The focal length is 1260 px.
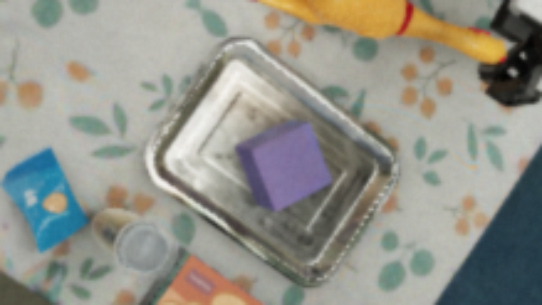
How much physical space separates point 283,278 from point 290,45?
0.834ft

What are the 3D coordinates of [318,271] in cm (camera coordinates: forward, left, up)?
(138.7, -5.2, -13.0)

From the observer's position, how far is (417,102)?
1422 millimetres

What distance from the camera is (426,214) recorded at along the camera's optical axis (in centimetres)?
143.5

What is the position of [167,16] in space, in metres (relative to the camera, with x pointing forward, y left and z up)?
(1.332, 0.109, 0.143)

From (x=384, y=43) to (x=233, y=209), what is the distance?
25.1 cm

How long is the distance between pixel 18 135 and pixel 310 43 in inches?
12.78

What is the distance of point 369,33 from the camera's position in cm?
136.0

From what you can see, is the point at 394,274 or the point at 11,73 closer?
the point at 11,73

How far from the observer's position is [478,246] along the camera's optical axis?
145.8 centimetres

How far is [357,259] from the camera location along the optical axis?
1.413 m

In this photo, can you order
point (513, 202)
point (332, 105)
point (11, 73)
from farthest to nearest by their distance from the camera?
point (513, 202)
point (332, 105)
point (11, 73)

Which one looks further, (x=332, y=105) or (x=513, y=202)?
(x=513, y=202)

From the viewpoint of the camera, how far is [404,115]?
1419 mm

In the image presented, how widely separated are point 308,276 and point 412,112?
8.63 inches

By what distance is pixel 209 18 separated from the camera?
1.345m

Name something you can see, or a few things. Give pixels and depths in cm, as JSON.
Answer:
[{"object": "steel tray", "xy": [204, 137], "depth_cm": 135.0}, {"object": "blue snack packet", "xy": [50, 212], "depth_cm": 128.3}, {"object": "purple cube", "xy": [268, 167], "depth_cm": 130.0}, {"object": "yellow rubber chicken", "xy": [384, 16], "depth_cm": 134.7}]

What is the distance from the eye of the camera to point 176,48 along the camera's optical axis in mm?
1337
